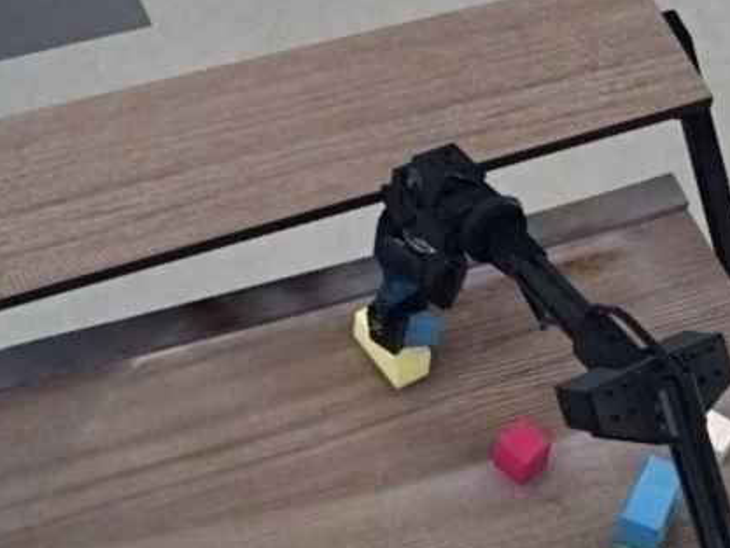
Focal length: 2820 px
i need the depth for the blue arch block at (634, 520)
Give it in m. 1.99 m.
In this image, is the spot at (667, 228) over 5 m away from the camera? No.
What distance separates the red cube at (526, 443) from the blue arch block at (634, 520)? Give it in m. 0.11 m.
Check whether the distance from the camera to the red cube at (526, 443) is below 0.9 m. No.
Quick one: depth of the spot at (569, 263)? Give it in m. 2.21 m.
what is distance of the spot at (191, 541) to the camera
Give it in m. 2.02 m.
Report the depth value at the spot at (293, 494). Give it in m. 2.06 m.
